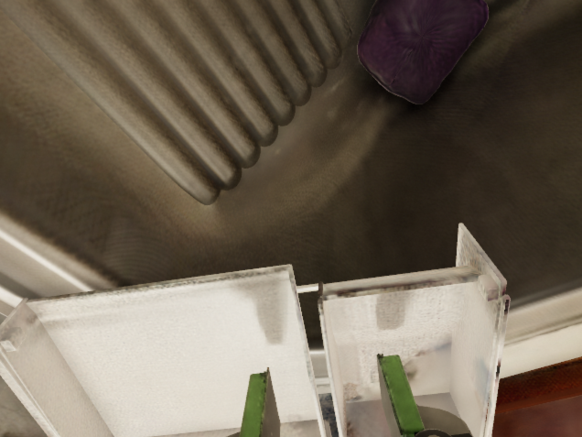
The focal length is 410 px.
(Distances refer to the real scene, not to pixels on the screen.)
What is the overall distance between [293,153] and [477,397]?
0.539 feet

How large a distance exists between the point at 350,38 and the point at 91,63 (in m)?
0.163

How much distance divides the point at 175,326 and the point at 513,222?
16.1 cm

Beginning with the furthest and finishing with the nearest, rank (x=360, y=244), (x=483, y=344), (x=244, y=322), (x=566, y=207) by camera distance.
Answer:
(x=360, y=244) > (x=566, y=207) > (x=244, y=322) > (x=483, y=344)

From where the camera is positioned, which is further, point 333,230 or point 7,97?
point 333,230

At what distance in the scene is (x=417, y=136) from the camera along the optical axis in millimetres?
267

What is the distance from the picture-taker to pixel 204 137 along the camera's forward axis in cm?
21.5

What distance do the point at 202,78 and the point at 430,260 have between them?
0.148m

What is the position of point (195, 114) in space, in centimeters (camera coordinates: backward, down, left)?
(-21.2, -5.3, 4.9)

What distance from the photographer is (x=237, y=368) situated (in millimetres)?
176

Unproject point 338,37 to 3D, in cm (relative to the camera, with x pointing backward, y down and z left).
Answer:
(-26.4, -11.6, -3.0)

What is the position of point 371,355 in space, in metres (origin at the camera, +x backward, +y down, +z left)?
(-0.184, 0.061, -0.036)

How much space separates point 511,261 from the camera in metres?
0.185

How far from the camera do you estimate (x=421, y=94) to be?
0.273 metres

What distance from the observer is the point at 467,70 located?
0.279 meters

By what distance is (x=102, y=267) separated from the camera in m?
0.166

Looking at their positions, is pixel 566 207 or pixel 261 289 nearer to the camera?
pixel 261 289

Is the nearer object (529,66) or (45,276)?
(45,276)

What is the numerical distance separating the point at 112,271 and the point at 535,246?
184 millimetres

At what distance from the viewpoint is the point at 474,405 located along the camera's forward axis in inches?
6.38

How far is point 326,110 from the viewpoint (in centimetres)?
26.9

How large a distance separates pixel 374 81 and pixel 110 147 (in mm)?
187

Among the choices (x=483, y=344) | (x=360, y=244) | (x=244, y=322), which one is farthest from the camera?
(x=360, y=244)
